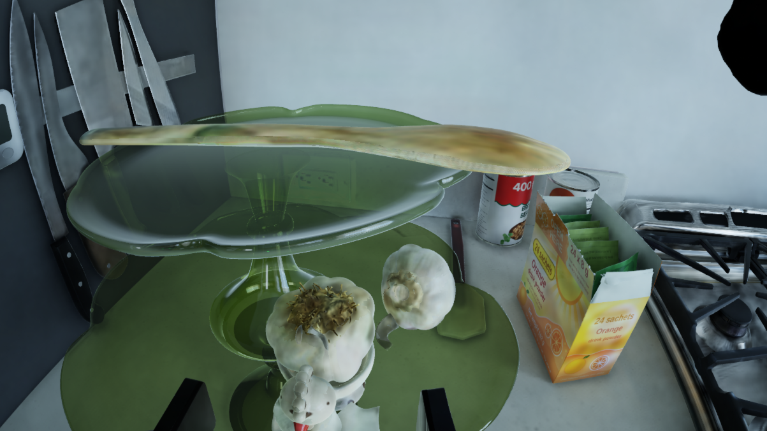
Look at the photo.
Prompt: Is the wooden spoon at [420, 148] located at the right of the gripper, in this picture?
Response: yep

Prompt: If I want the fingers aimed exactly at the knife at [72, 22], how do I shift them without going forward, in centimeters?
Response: 28.0 cm left and 20.1 cm up

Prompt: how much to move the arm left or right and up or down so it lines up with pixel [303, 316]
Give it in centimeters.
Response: 0.8 cm left and 0.7 cm up

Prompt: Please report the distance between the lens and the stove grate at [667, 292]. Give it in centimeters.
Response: 34.5 cm

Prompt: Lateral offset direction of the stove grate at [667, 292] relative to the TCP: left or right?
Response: right

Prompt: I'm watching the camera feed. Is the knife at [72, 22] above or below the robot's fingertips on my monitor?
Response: above

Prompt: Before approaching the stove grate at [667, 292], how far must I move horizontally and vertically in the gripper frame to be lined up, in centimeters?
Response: 38.3 cm right and 9.7 cm down

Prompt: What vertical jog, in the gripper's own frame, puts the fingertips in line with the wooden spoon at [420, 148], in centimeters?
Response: 7.6 cm up

